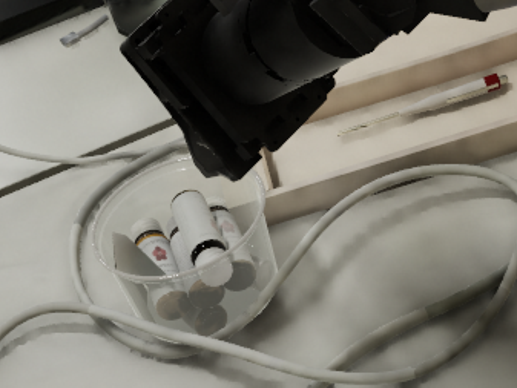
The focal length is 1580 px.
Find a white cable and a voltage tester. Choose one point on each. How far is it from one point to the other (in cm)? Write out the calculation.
White cable: pixel (120, 335), depth ≈ 104.2 cm
Voltage tester: pixel (450, 95), depth ≈ 111.8 cm
Offset across the image ≈ 28.0 cm
Depth offset = 111.8 - 104.2 = 7.6 cm
Distance = √(offset across the image² + depth offset²) = √(28.0² + 7.6²) = 29.0 cm
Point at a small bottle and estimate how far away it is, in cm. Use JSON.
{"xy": [194, 224], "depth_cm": 101.4}
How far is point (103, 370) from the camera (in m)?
1.035
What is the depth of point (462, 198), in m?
1.058
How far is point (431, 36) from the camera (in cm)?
118.3
